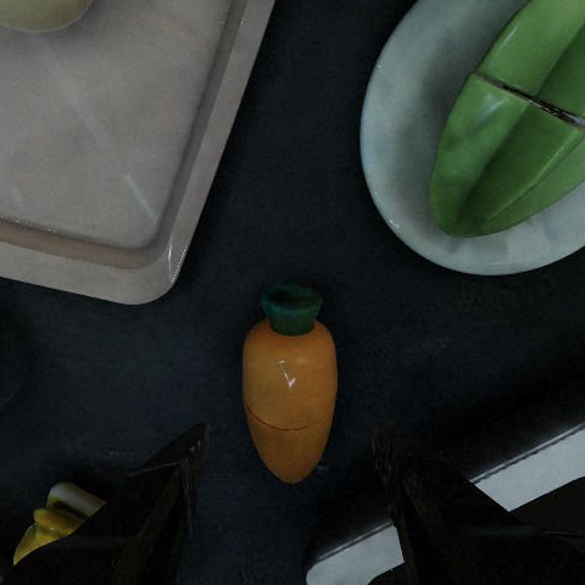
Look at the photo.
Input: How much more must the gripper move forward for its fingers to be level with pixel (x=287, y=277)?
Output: 4 centimetres.
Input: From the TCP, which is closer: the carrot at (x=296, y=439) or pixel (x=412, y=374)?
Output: The carrot.
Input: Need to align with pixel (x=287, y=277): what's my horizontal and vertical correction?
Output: 0 centimetres left, 4 centimetres up.
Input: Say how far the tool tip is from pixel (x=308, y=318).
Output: 4 centimetres.
